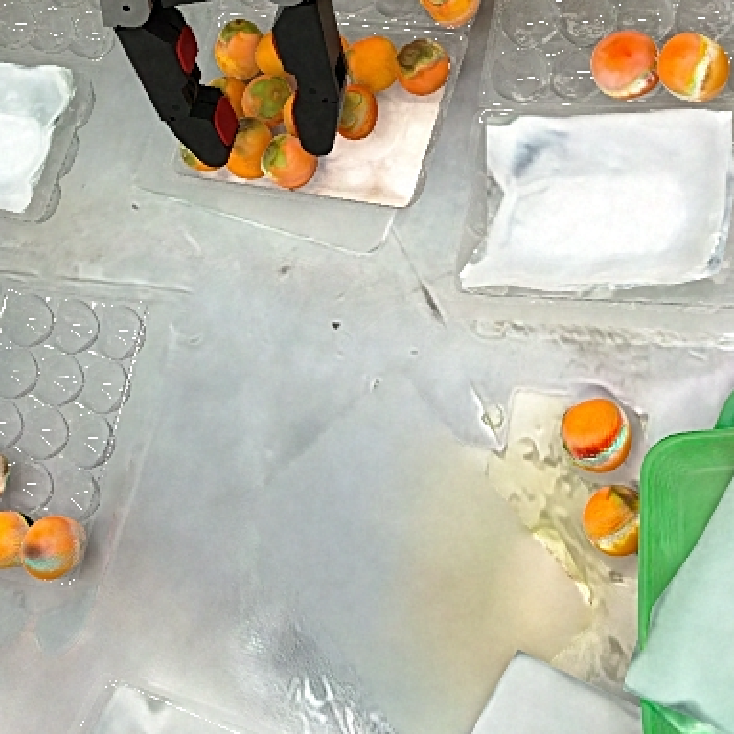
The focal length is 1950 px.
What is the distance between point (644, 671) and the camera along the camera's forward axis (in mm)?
1179

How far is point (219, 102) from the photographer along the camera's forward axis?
1.466m

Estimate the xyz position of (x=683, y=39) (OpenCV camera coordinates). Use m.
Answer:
(0.222, -0.230, 1.369)

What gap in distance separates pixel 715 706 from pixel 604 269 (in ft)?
1.133

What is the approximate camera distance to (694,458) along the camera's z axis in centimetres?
121.5

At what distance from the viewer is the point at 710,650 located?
3.844 ft

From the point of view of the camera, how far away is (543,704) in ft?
4.336

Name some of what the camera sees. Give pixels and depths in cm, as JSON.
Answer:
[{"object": "orange persimmon", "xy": [282, 154], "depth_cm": 149.4}]

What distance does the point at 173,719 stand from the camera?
4.632 feet

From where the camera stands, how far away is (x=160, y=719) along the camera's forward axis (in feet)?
4.651

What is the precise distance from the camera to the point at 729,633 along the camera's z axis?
1.172 meters

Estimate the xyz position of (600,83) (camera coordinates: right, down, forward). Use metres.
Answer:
(0.168, -0.204, 1.400)
